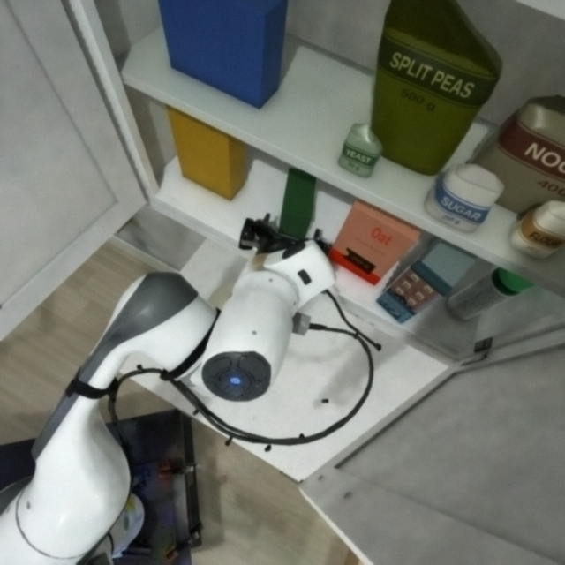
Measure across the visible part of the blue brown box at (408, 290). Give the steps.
Physical size ≈ 7.1 cm
Endpoints: (396, 278), (426, 307)
Size in the image = √((426 − 396)² + (307 − 278)²) = 42 px
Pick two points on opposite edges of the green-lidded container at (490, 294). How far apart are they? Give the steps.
Physical size ≈ 5.5 cm
Endpoints: (482, 277), (496, 305)
Size in the image = √((496 − 482)² + (305 − 277)²) = 31 px
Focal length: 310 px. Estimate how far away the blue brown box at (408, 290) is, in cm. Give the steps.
Depth = focal length × physical size ÷ size in the image = 310 × 7.1 ÷ 42 = 52.4 cm
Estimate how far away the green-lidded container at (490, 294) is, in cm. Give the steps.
Depth = focal length × physical size ÷ size in the image = 310 × 5.5 ÷ 31 = 55.0 cm
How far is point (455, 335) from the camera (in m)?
0.629
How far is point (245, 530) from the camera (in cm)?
165.5
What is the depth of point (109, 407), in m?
0.399
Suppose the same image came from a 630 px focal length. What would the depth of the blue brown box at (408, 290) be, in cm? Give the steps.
Depth = focal length × physical size ÷ size in the image = 630 × 7.1 ÷ 42 = 106.5 cm
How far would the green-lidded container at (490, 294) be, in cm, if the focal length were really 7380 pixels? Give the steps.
Depth = focal length × physical size ÷ size in the image = 7380 × 5.5 ÷ 31 = 1309.4 cm
